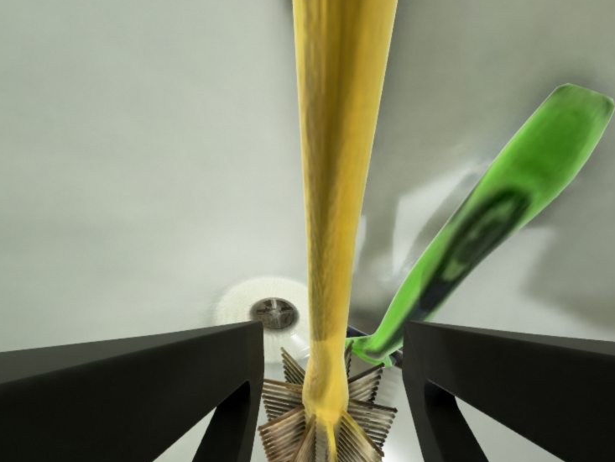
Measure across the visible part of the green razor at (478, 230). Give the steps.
Actual size ≈ 9.1 cm
Endpoints: (365, 361), (599, 93)
Size in the image = √((599 - 365)² + (361 - 93)²) = 356 px
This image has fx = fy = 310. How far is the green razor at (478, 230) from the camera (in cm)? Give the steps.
Depth = focal length · actual size / size in the image = 310 · 9.1 / 356 = 7.9 cm
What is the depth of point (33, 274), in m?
0.086
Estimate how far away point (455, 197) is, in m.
0.090
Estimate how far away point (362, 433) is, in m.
0.087
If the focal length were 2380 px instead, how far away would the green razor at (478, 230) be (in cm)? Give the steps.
Depth = focal length · actual size / size in the image = 2380 · 9.1 / 356 = 60.8 cm
